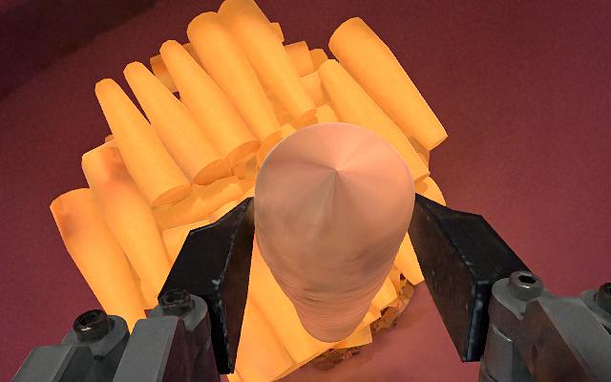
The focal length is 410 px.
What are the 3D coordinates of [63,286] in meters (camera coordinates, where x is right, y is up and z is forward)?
(-0.221, -0.088, 0.377)

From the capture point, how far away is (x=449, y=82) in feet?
1.258

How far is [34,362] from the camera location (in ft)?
0.174

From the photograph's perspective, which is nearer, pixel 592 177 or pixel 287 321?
pixel 592 177

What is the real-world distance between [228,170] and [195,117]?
0.184 ft

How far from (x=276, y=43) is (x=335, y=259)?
0.317m

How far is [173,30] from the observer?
449 mm

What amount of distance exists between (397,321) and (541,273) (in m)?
0.295

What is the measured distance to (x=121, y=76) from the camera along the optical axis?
45.0 cm

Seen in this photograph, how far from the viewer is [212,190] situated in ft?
1.260

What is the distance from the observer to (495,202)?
0.322 meters

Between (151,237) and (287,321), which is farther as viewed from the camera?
(151,237)

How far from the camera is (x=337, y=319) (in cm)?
16.0

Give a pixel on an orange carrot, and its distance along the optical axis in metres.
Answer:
(313,217), 0.104 metres

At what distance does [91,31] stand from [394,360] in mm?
404

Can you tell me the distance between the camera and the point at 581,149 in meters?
0.212

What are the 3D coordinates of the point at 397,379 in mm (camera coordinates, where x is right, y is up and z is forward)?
(66, -136, 297)

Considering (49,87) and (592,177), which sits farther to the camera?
(49,87)
